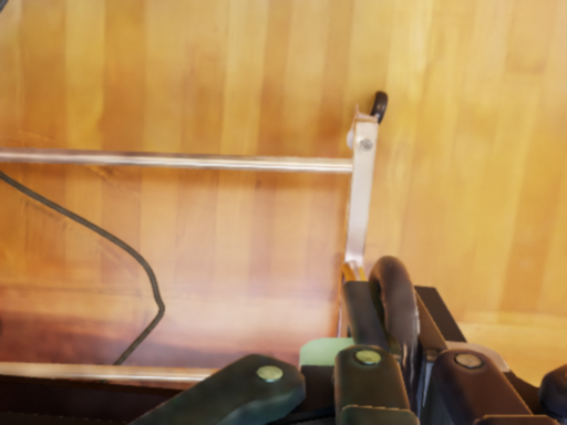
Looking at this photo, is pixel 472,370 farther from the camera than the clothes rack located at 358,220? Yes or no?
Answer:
no
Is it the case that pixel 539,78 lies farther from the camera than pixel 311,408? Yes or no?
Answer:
yes
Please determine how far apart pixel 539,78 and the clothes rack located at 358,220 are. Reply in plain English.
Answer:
The real-world distance between pixel 539,78 and the clothes rack located at 358,220 is approximately 0.326 metres.
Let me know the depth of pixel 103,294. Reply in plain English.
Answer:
Pixel 103,294 has a depth from the camera of 0.972 metres.
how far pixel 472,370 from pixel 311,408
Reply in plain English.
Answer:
The vector from pixel 472,370 to pixel 311,408 has a length of 0.030 metres.
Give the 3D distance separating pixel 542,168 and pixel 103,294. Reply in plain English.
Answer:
The 3D distance between pixel 542,168 and pixel 103,294 comes to 0.645 metres.
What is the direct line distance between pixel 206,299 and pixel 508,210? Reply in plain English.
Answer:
A string stretched from pixel 206,299 to pixel 508,210 would measure 0.449 metres.
